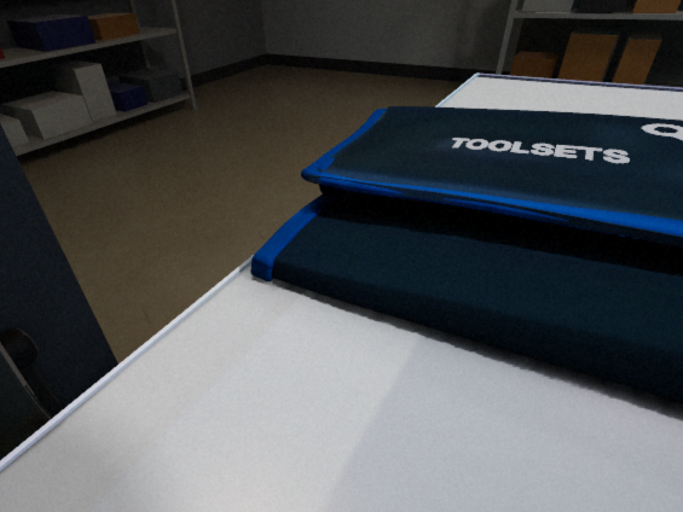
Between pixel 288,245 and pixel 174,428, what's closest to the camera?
Pixel 174,428

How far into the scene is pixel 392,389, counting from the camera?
5.3 inches

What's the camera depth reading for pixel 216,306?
6.5 inches

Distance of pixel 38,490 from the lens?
4.1 inches

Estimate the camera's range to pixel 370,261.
6.3 inches

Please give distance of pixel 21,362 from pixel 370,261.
24.2 inches

